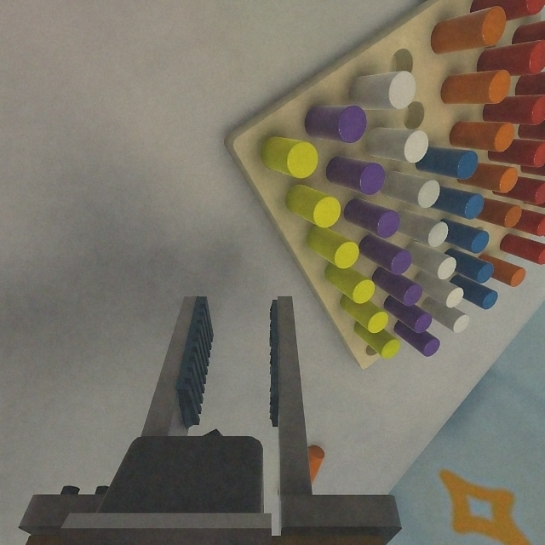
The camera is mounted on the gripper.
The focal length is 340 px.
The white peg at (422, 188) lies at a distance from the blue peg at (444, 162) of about 25 mm.
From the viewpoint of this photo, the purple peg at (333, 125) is 141 mm away.
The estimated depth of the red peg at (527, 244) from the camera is 244 mm.
